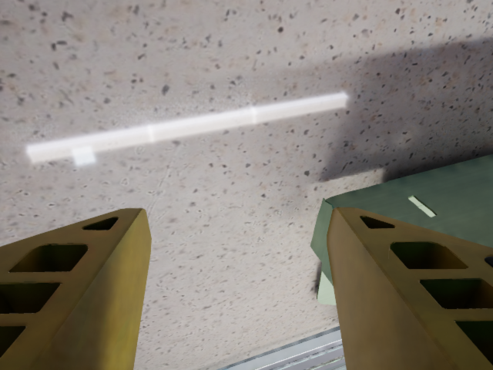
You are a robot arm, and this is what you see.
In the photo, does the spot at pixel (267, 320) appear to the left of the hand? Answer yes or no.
No

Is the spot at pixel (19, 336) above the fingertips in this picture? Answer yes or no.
No

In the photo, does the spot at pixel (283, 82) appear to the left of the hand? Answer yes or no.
No

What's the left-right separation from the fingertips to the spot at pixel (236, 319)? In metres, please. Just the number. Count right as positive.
-0.003

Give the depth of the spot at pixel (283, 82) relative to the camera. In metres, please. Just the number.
0.179

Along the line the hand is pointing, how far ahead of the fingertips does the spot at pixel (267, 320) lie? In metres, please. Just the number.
0.102

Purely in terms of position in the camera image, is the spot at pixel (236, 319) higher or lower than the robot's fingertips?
Lower

